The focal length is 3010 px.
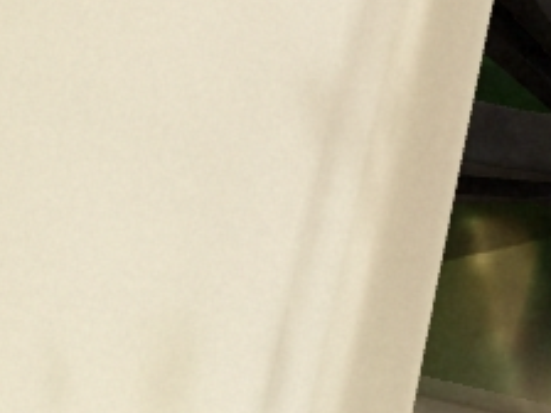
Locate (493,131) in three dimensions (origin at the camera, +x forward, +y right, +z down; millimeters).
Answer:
(492, 36, -12)

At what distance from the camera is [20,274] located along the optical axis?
30.7cm

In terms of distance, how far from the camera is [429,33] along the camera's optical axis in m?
0.33

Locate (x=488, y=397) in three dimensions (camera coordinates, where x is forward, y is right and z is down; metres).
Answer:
(0.507, 0.036, 0.032)

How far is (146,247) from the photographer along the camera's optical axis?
0.31 metres

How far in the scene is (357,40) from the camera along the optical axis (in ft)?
1.06

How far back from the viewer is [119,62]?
31.7cm

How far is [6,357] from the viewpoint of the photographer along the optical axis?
0.997ft

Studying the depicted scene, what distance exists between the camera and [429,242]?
36.5cm

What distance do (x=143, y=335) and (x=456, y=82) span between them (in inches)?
2.95

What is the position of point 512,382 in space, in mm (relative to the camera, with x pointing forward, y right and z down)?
(507, 40, 30)

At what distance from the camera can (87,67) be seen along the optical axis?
31.6 centimetres

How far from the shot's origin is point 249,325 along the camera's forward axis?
309 millimetres
